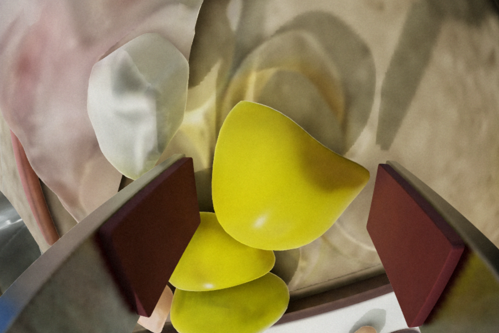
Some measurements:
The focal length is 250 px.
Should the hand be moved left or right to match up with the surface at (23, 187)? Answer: Left.
